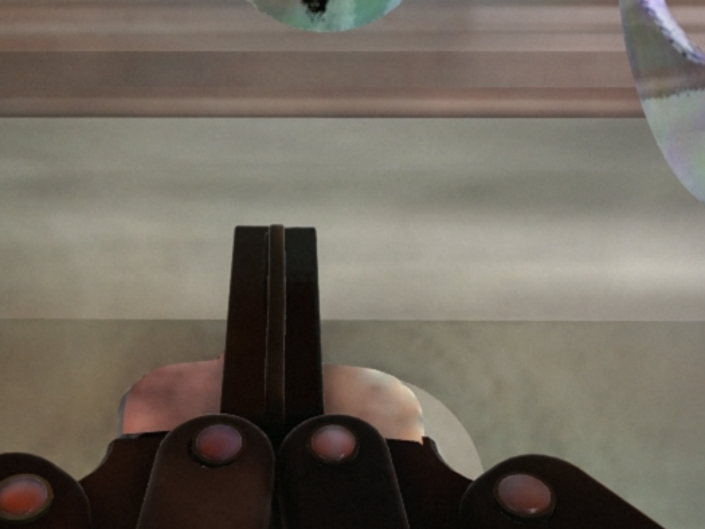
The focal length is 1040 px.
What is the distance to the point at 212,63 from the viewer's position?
0.277 meters

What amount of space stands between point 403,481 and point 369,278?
0.282 metres

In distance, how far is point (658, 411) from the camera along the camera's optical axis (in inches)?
15.43

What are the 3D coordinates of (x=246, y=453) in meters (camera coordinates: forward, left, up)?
(0.103, 0.011, -0.019)

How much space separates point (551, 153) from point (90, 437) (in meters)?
0.195

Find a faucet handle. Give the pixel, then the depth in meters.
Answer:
[693,125], 0.198 meters

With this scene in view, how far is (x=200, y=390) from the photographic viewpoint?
4.56 inches

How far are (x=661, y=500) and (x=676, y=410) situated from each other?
0.033m

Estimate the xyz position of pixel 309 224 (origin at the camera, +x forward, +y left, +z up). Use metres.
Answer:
(0.379, 0.016, 0.014)

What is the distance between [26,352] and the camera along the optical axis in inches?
15.05

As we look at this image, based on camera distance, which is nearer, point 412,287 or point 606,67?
point 606,67

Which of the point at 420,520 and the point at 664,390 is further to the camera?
the point at 664,390

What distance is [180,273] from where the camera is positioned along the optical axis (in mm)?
385

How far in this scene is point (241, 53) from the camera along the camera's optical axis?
277 mm

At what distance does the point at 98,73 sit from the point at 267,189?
101 mm

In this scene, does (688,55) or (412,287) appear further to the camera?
(412,287)

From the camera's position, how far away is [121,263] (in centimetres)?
38.3

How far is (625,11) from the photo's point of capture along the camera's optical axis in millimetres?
224
